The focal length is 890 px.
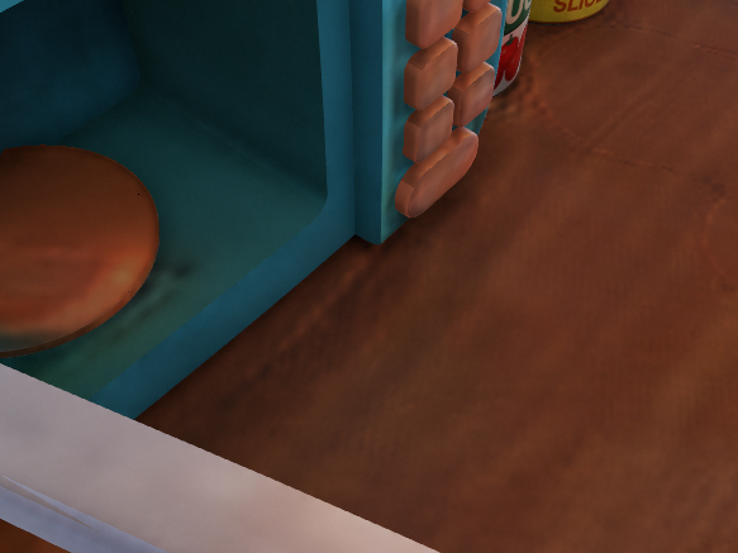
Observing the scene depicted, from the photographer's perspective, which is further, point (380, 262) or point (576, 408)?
point (380, 262)

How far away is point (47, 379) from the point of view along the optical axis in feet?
0.813

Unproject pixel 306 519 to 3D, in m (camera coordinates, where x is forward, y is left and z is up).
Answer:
(0.088, 0.006, -0.024)

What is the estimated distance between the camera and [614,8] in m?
0.409

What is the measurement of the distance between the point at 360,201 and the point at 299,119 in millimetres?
40

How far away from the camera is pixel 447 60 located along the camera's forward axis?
0.843 ft

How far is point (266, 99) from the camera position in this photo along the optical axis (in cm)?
27.1

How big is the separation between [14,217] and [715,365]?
22.6 cm

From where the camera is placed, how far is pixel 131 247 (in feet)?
0.877

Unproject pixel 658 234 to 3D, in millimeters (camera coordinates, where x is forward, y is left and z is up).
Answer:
(320, -106, 15)

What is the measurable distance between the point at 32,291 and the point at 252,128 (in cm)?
8.4

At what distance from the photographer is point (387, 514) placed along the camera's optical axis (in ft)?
0.824

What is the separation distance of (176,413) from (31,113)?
0.353ft

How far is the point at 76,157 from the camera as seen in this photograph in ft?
0.954

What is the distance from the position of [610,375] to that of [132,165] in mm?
171

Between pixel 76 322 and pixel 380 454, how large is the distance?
94 mm

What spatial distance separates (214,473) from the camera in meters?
0.091

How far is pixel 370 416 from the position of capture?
27.1 centimetres

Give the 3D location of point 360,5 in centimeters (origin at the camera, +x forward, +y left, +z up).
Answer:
(23.4, 0.2, 7.1)

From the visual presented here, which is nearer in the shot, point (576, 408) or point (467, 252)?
point (576, 408)
